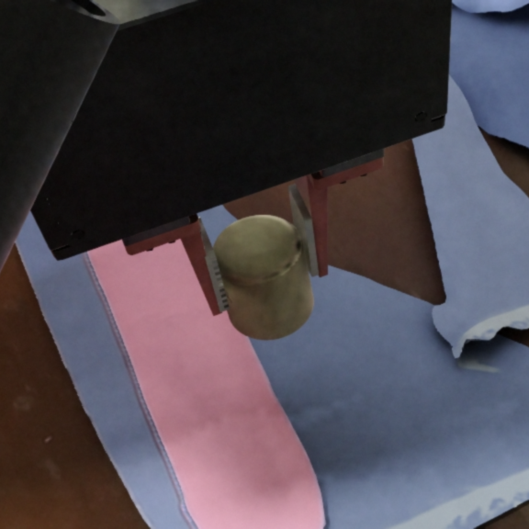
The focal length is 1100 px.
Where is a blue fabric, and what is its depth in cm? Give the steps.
Position in the image: (86, 339)
Edges: (74, 385), (131, 363)
Span in the image = √((131 - 74)² + (385 - 363)²) = 61 px
True span ≈ 2.8 cm
Depth = focal length × true span / span in the image = 1100 × 2.8 / 61 = 50.5 cm
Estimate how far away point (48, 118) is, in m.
0.196
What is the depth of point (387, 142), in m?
0.374
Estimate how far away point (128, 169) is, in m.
0.334
